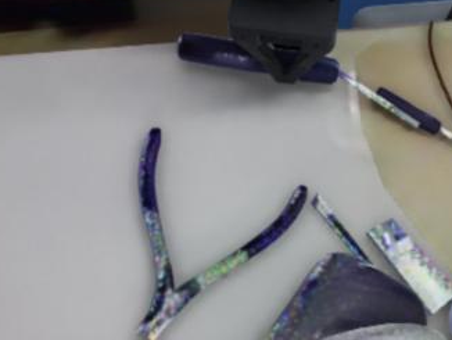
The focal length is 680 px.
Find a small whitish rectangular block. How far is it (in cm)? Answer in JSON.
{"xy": [440, 294], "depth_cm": 46.0}
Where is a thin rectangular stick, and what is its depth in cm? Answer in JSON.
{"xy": [352, 247], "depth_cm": 47.1}
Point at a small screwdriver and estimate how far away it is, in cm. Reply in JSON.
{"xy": [413, 111], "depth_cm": 51.4}
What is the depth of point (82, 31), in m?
0.876
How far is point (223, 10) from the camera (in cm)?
90.4
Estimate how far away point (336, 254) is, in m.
0.453
